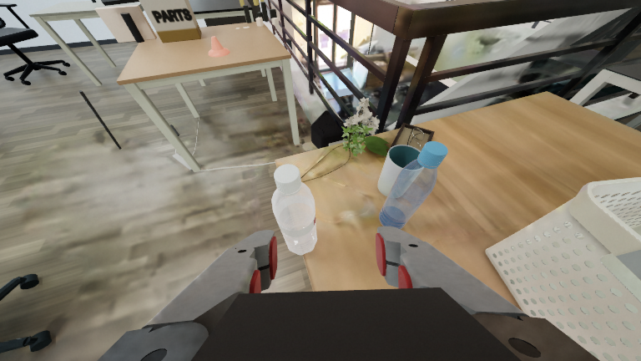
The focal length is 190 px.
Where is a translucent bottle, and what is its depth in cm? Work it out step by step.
Location: (290, 223)
Opposite edges: (278, 224), (315, 215)
Size in pixels = √((315 - 278)² + (224 - 215)²) = 38 px
Physical size ≈ 5.8 cm
Distance from the camera = focal length · physical size / size in pixels = 190 · 5.8 / 38 = 29.0 cm
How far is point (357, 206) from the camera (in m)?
0.458
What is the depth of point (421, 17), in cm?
62.5
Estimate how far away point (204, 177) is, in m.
1.483
